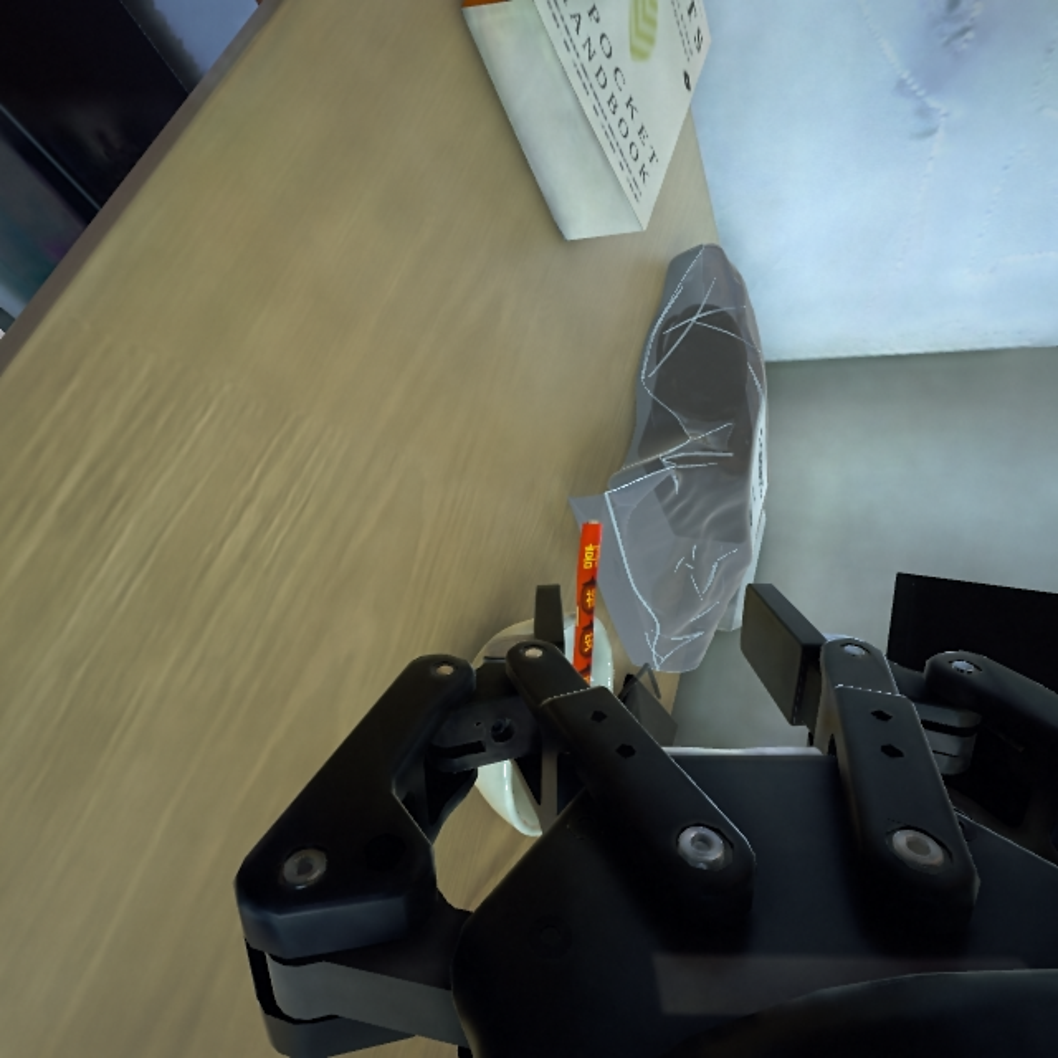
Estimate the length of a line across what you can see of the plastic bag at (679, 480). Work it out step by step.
Real size ≈ 32.2 cm
Edges: (615, 629), (753, 312)
Apparent size = √((753 - 615)² + (629 - 312)²) = 346 px
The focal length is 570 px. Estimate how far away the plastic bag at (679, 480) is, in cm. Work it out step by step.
Distance from the camera = focal length · real size / apparent size = 570 · 32.2 / 346 = 53.0 cm
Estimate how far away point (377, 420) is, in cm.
27.5
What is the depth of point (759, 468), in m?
0.552
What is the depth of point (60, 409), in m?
0.171
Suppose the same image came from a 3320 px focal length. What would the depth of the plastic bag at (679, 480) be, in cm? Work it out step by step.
Distance from the camera = focal length · real size / apparent size = 3320 · 32.2 / 346 = 309.0 cm
